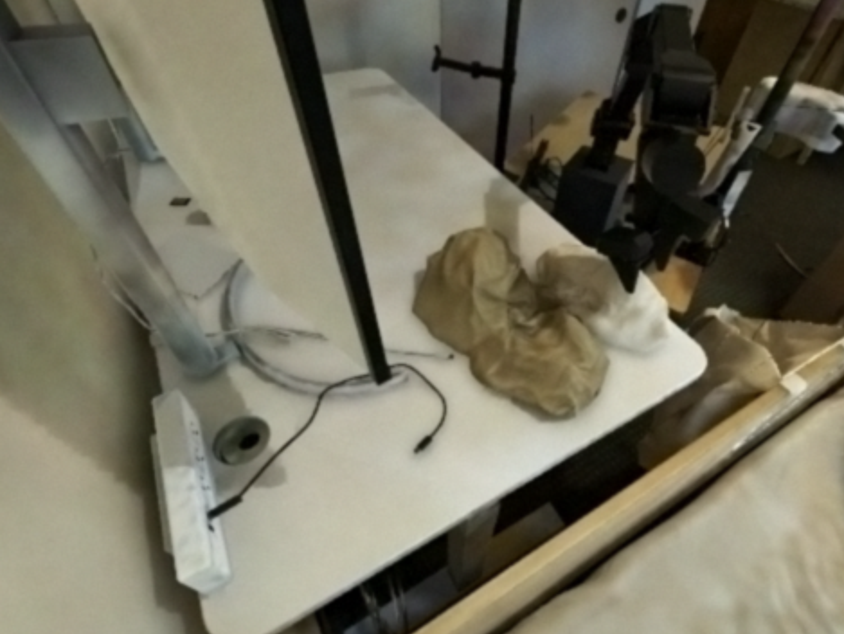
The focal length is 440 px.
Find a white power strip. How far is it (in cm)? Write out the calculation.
Pixel: (191, 467)
Edges: (163, 394), (206, 594)
Size in the image = sqrt((206 - 163)^2 + (594 - 394)^2) = 205 px
Physical size ≈ 22.3 cm
Depth = focal length * physical size / size in the image = 440 * 22.3 / 205 = 47.9 cm
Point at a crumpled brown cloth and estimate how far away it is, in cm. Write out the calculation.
Pixel: (517, 317)
Edges: (435, 252), (586, 408)
Size in the image = sqrt((586 - 435)^2 + (408 - 252)^2) = 217 px
Physical size ≈ 34.2 cm
Depth = focal length * physical size / size in the image = 440 * 34.2 / 217 = 69.3 cm
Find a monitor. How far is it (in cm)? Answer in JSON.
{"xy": [197, 20], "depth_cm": 21.6}
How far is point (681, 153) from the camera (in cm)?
47.3
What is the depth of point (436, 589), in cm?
127.1
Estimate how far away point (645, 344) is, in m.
0.671
